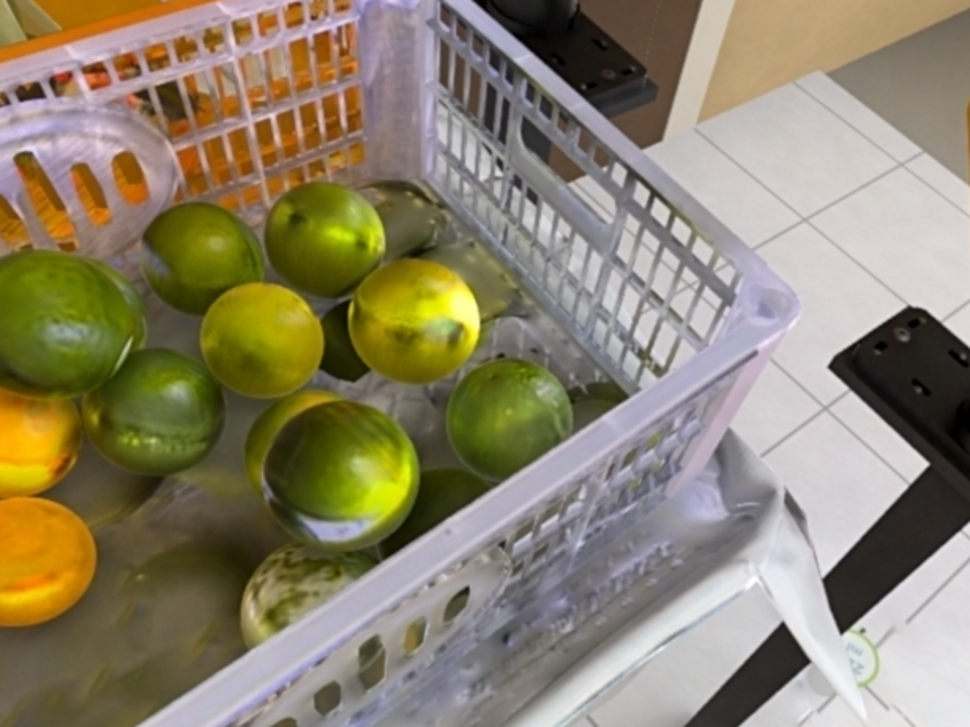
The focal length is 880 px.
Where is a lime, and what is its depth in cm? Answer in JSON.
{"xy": [16, 330], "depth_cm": 33.3}
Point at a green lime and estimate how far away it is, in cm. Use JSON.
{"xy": [319, 237], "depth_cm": 43.7}
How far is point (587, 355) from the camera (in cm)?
48.9
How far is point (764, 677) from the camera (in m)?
0.846
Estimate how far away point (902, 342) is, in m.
0.545
